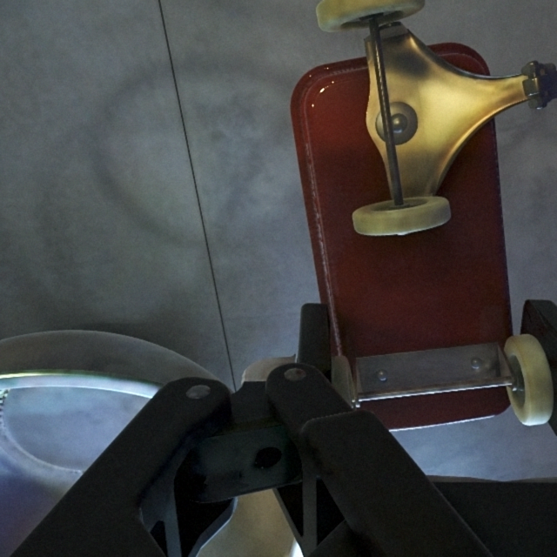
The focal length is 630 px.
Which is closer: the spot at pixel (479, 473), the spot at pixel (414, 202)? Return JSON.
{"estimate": "spot at pixel (414, 202)"}
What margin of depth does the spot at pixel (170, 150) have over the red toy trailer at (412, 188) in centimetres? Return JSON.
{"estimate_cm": 9.1}
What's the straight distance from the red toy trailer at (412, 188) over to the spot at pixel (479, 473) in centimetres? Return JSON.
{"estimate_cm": 29.0}
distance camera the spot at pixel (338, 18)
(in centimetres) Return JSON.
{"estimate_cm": 12.3}
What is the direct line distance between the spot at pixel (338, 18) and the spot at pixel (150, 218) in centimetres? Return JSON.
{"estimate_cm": 14.9}
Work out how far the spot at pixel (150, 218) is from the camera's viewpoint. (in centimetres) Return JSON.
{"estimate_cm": 25.5}
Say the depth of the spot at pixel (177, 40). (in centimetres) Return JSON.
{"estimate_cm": 21.7}
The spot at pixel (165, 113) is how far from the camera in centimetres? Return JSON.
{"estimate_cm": 23.1}
